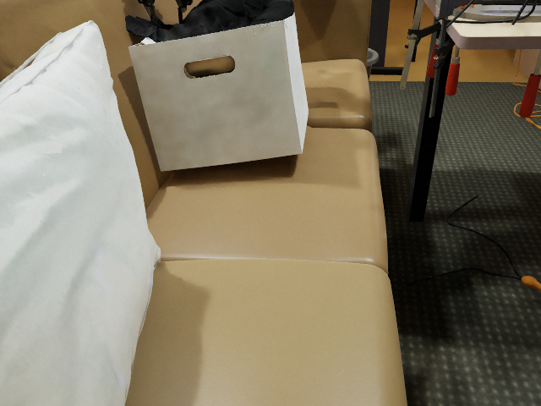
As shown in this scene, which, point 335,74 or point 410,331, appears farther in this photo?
point 335,74

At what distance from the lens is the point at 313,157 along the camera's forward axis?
110.6 centimetres

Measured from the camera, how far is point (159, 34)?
105.4cm

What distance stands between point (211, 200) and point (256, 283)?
1.015ft

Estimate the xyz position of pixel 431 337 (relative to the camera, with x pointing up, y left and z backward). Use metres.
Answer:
(-0.352, -0.421, -1.222)

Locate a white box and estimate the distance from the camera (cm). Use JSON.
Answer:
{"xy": [258, 123], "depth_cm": 95.8}

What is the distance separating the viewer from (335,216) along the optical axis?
35.08 inches

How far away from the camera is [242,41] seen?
897mm

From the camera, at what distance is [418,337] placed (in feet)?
4.013

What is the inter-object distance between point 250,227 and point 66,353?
50.6 cm

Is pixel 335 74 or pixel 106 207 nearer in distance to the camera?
pixel 106 207

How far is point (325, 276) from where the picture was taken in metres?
0.725

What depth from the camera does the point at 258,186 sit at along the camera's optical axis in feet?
3.292

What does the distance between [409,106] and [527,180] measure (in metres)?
0.894

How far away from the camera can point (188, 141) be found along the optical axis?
99.2 centimetres

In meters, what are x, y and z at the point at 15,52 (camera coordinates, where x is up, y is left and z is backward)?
(0.233, 0.396, -0.721)

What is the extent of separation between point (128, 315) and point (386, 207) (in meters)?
1.382

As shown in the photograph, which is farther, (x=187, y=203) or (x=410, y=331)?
(x=410, y=331)
